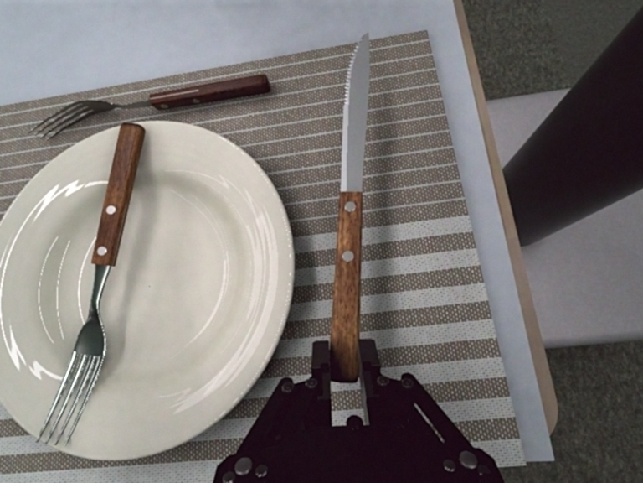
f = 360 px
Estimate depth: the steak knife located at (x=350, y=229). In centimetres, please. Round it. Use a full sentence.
Judging by eye, the steak knife located at (x=350, y=229) is 19 centimeters from the camera.

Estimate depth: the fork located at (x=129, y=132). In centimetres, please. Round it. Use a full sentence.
Judging by eye, the fork located at (x=129, y=132) is 24 centimeters from the camera.

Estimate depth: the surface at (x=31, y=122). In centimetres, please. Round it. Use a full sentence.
Judging by eye, the surface at (x=31, y=122) is 30 centimeters from the camera.

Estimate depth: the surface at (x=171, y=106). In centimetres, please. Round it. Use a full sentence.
Judging by eye, the surface at (x=171, y=106) is 28 centimeters from the camera.

